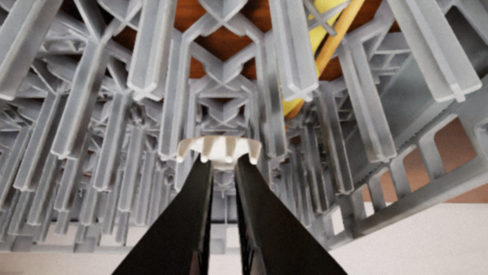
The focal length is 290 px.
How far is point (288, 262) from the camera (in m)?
0.07
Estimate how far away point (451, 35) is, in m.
0.10
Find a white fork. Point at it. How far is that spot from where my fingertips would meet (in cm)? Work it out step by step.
Where the fingertips would meet: pixel (223, 157), depth ~ 13.3 cm
White fork: pixel (222, 154), depth ~ 11.4 cm
Ahead = object depth - fingertip depth = 11.4 - 13.3 = -1.9 cm
Right of the fingertips ~ -0.1 cm
Down from the fingertips ~ -0.3 cm
Straight-line distance = sqrt(ahead**2 + right**2 + down**2) = sqrt((-1.9)**2 + (-0.1)**2 + (-0.3)**2) = 1.9 cm
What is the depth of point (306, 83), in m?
0.10
